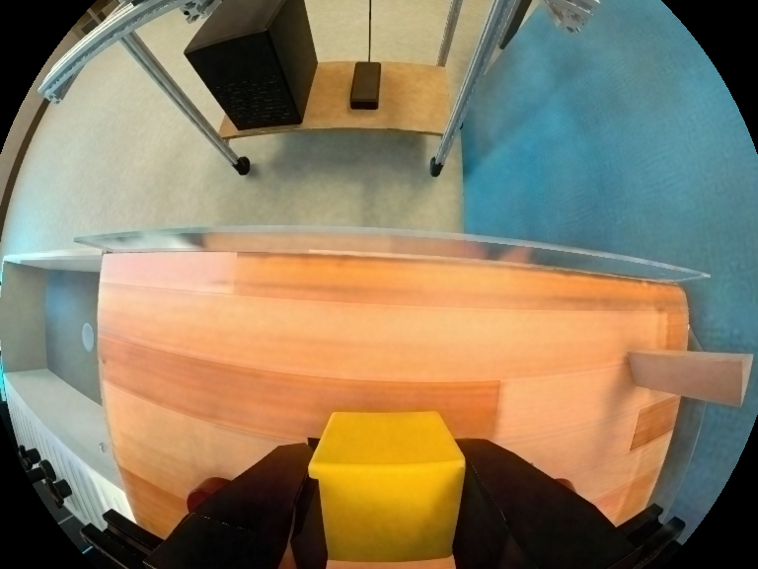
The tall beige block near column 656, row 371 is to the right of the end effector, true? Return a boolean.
True
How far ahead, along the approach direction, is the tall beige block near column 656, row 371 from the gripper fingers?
2.6 cm
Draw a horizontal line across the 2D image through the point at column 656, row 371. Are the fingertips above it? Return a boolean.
False
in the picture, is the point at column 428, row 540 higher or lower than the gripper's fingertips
Lower
